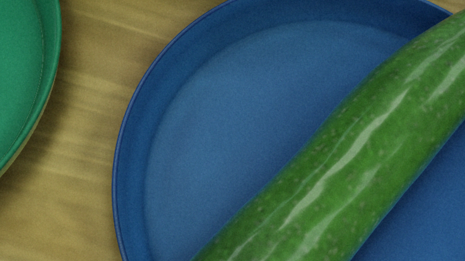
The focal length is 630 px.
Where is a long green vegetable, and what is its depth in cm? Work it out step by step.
Location: (422, 80)
Endpoints: (322, 122), (401, 196)
Size in the image = √((401 - 322)² + (196 - 122)²) = 108 px
Actual size ≈ 4.0 cm
Depth = focal length × actual size / size in the image = 630 × 4.0 / 108 = 23.3 cm
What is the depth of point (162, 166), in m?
0.252
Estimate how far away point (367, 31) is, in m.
0.300
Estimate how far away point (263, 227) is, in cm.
20.7
